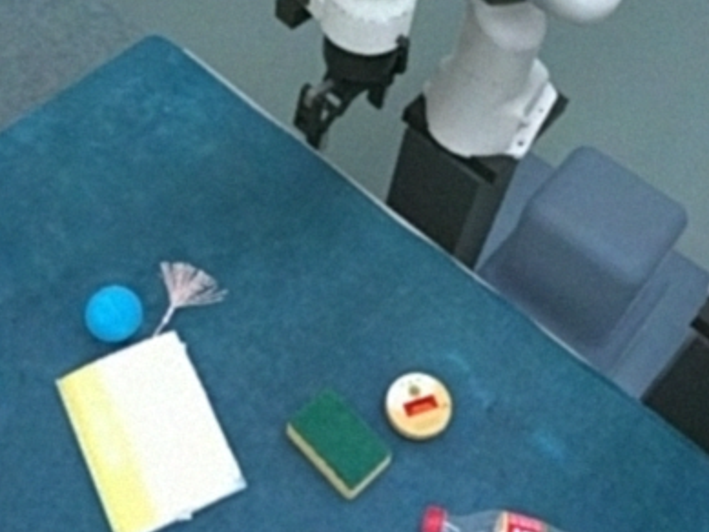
Query: How long is the sponge near (318, 438) please?
Result: ~0.111 m
Query: From this photo, how wide is the sponge near (318, 438)?
Result: ~0.071 m
Query: Tell me how wide the blue ball near (119, 319) is.
Result: ~0.064 m
